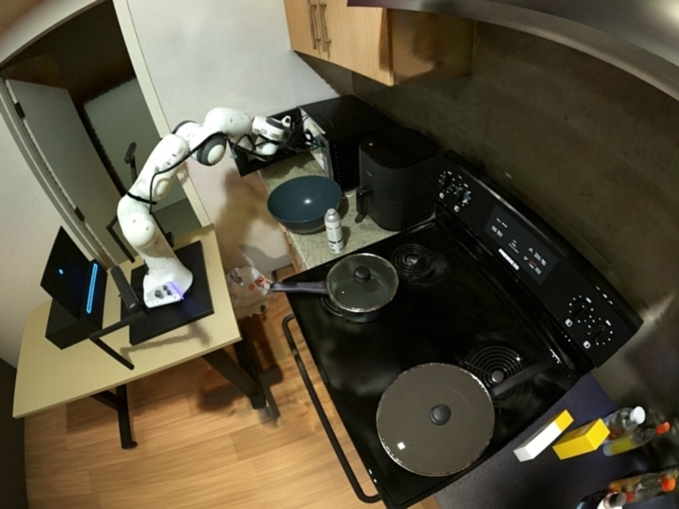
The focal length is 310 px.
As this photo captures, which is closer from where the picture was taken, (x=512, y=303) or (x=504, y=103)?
(x=504, y=103)

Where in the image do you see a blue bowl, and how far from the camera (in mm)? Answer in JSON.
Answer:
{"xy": [308, 195], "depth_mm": 1308}

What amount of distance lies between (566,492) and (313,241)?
47.10 inches

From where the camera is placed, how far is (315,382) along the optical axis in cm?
170.5

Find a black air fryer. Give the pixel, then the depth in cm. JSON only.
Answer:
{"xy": [404, 195], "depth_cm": 104.6}

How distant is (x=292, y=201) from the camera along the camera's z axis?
1.297 metres

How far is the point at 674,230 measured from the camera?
1.214 ft

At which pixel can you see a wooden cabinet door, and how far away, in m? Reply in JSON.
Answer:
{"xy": [365, 55], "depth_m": 0.733}

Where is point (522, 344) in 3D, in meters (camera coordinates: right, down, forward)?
(0.524, 0.260, 0.760)

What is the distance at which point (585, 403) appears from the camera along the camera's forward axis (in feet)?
2.088

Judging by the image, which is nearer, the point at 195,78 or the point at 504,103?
the point at 504,103

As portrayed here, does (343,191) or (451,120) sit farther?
(343,191)

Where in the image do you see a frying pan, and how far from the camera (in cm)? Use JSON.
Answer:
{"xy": [506, 385], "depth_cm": 62.8}

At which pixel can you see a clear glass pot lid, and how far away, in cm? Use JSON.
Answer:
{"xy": [378, 280], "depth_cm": 81.8}

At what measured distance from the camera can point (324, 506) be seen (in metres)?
1.215

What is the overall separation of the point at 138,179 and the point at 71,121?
1560 millimetres

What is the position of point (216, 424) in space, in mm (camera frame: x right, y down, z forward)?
(-726, 1004, 1547)

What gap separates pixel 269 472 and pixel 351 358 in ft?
3.684

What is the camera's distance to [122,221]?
2.578 feet

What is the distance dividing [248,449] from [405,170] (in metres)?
1.608

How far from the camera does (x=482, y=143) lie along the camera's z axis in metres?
0.866

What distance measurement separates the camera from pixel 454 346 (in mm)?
792
